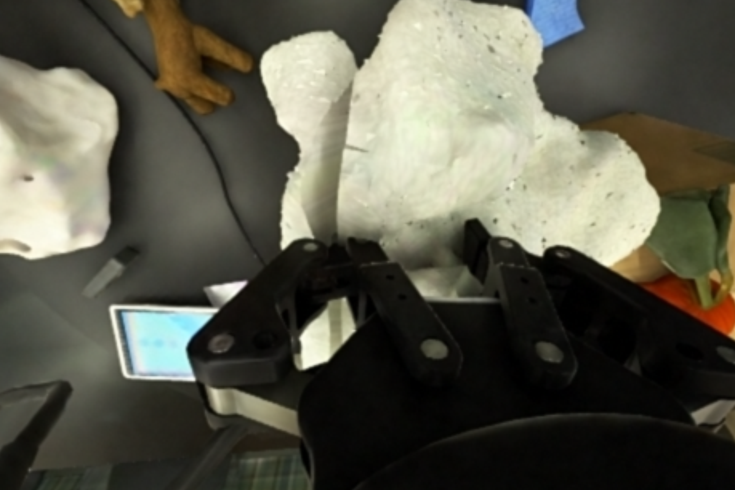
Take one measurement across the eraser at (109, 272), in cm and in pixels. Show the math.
Actual size: about 13.3 cm
Opposite edges: (88, 296), (132, 248)
Apparent size = sqrt((132 - 88)^2 + (296 - 248)^2) = 65 px
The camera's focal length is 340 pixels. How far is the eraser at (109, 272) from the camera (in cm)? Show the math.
Distance from the camera = focal length * actual size / apparent size = 340 * 13.3 / 65 = 69.6 cm
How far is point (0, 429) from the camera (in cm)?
102.6
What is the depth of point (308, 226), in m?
0.127
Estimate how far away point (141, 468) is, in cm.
122.7
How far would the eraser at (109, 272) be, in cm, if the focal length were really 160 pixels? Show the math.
Distance from the camera = focal length * actual size / apparent size = 160 * 13.3 / 65 = 32.7 cm
